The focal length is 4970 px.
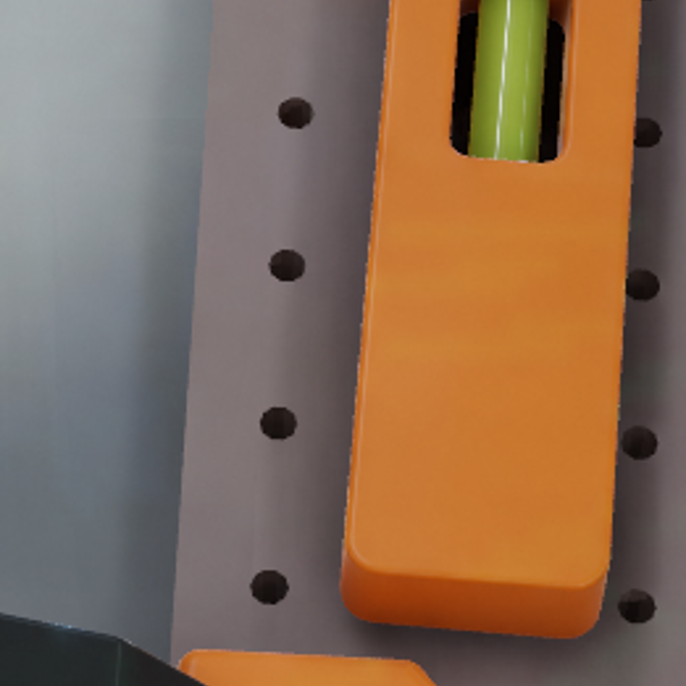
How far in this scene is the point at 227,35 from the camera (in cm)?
72.9

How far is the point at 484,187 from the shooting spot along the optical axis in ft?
2.287

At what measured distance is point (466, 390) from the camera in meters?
0.682

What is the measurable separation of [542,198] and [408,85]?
0.026m

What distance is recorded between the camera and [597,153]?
0.700 meters

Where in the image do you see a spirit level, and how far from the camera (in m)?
(513, 492), 0.674 m

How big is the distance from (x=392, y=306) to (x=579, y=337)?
0.026 metres

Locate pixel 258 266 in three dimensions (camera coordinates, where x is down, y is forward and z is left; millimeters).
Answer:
(-11, 711, 12)

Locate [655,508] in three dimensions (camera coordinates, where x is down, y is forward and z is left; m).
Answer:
(0.023, 0.695, -0.044)

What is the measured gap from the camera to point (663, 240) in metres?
0.715

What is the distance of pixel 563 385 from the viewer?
68.3 cm

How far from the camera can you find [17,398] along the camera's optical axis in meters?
0.714

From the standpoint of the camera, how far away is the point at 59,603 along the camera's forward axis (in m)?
0.699

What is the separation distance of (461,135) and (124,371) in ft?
0.202
